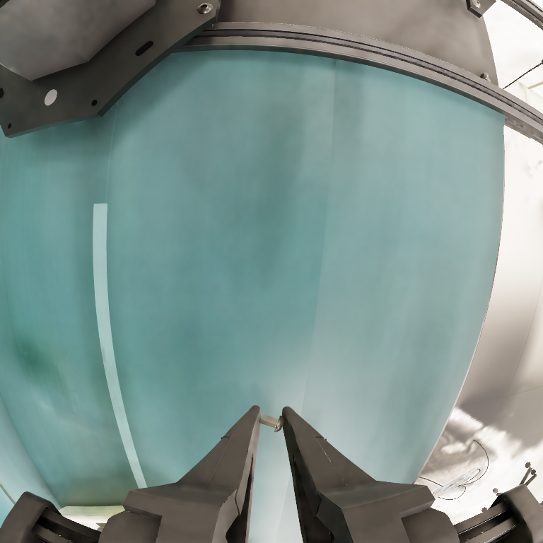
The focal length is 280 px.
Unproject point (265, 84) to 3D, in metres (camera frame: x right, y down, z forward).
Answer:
(-0.004, -0.114, 0.144)

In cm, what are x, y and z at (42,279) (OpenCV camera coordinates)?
(-17.9, 0.6, 16.8)

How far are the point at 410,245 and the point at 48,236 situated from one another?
0.256m

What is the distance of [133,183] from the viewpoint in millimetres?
155

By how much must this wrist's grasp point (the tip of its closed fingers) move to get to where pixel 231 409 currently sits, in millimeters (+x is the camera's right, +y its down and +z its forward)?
(-29, 32, 70)

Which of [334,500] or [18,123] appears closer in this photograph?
[334,500]

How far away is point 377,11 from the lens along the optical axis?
0.440 ft

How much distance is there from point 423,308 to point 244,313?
0.122 metres

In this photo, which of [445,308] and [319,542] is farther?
[445,308]

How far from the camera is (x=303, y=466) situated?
0.079 meters

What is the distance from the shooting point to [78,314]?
0.567 feet

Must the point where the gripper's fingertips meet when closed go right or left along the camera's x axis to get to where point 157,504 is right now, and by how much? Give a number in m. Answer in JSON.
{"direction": "left", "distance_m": 0.027}

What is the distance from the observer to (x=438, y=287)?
0.169 m

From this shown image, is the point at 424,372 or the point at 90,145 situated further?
the point at 424,372

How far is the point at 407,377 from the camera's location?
0.601 feet

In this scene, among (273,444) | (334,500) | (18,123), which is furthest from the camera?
(273,444)

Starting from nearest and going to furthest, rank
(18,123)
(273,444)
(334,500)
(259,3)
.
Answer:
(334,500) → (18,123) → (259,3) → (273,444)

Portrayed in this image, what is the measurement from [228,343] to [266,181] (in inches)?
4.09

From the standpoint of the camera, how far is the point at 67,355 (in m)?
0.180

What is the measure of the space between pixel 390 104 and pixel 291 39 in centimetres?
7.4

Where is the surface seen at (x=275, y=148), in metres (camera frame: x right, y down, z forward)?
(0.002, -0.072, 0.152)

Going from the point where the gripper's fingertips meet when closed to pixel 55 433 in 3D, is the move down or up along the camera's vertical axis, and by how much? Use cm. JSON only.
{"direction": "down", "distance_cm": 10.4}

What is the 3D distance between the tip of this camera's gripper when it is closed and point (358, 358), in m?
0.086

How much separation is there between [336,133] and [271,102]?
0.142ft

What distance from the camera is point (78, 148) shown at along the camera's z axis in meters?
0.149

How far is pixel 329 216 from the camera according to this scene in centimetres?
16.0

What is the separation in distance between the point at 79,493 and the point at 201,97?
466 millimetres
